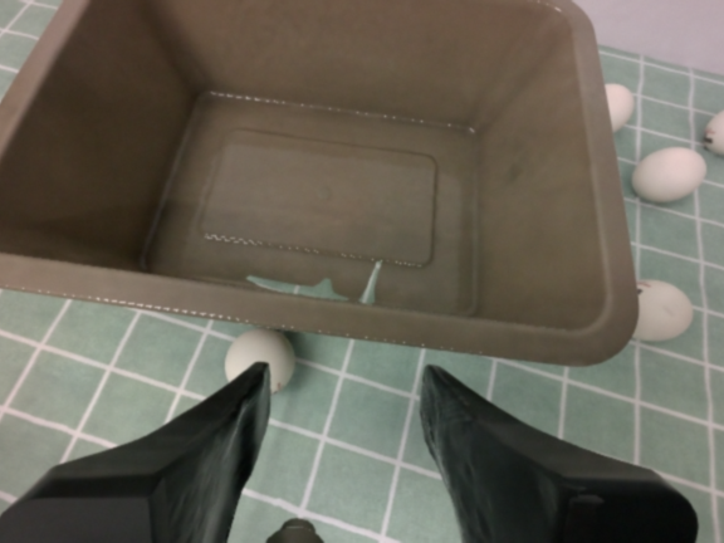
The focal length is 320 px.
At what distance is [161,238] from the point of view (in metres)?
0.22

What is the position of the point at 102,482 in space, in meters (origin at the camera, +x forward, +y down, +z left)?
(0.044, 0.031, 0.038)

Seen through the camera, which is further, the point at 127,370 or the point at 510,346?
the point at 127,370

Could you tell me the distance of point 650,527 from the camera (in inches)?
2.02

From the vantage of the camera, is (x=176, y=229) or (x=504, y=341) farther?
(x=176, y=229)

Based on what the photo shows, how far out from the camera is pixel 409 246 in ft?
0.78

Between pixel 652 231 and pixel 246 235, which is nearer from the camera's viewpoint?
pixel 246 235

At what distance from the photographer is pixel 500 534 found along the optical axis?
0.208ft

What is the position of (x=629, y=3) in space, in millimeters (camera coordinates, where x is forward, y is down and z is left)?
(295, -238, -235)

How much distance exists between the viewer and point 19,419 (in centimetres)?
18.1

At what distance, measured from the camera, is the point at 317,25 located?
0.22 m

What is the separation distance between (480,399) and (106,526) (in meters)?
0.08

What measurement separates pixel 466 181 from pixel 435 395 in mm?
204

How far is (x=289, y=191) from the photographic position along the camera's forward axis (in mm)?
242

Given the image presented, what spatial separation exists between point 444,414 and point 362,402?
12.0cm

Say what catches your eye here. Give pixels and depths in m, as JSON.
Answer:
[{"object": "brown box", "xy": [480, 213], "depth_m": 0.247}, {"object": "white table tennis ball", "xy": [670, 167], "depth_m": 0.242}]

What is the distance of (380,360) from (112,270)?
156 mm

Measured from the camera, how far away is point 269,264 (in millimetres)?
224
